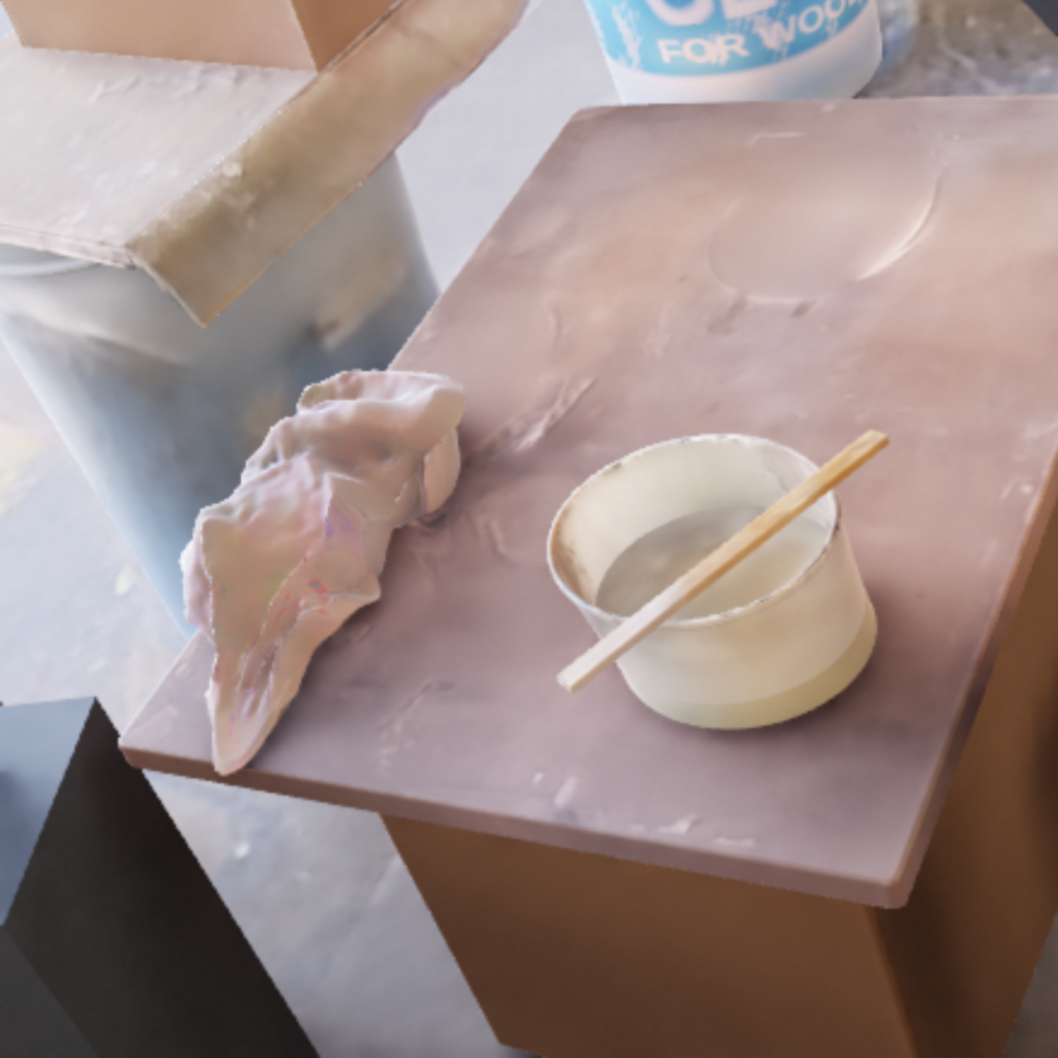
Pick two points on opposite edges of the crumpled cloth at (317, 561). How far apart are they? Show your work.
Actual size ≈ 8.5 cm
Opposite edges: (232, 494), (368, 602)
Apparent size = √((368 − 232)² + (602 − 494)²) = 174 px
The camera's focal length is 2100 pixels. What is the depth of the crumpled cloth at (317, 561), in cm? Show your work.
Distance from the camera = focal length × actual size / apparent size = 2100 × 8.5 / 174 = 102.6 cm
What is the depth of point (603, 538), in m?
0.96
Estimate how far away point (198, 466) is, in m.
1.46
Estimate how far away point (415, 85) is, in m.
1.37
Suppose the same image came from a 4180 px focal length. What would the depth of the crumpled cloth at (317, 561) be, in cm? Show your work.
Distance from the camera = focal length × actual size / apparent size = 4180 × 8.5 / 174 = 204.2 cm
